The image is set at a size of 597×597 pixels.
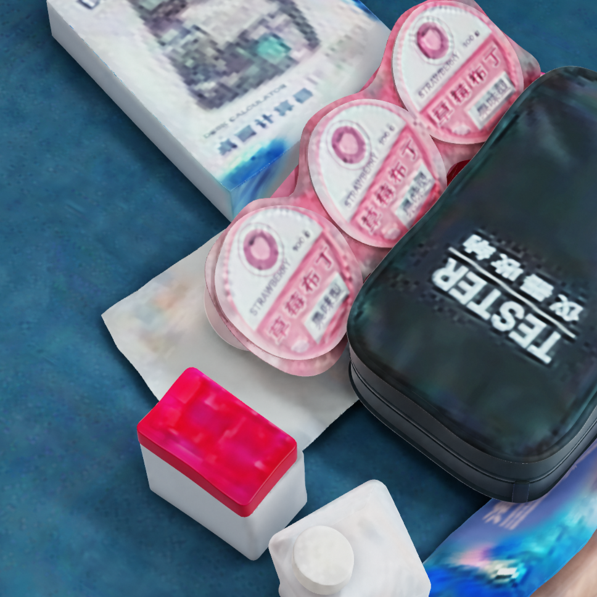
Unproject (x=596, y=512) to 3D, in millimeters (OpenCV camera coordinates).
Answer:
(133, 95, 913)

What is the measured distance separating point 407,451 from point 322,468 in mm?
42

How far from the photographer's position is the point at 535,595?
0.909 meters

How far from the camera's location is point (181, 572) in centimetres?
94.9

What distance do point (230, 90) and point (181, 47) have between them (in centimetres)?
3.7

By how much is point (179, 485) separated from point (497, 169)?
215 millimetres

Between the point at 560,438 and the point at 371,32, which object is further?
the point at 371,32

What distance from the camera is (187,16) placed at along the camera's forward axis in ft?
3.472

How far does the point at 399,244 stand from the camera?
3.145 ft

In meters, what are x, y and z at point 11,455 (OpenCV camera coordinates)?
(-0.137, 0.075, 0.977)

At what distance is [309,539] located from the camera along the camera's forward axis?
848 mm

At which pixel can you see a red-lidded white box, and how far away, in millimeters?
[264, 493], 897 millimeters

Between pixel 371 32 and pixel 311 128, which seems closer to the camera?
pixel 311 128

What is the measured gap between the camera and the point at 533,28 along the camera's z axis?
1094mm

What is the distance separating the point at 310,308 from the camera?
949mm

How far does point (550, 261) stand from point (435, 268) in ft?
0.176

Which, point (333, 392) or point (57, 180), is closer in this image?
point (333, 392)

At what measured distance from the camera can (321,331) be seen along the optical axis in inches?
37.36
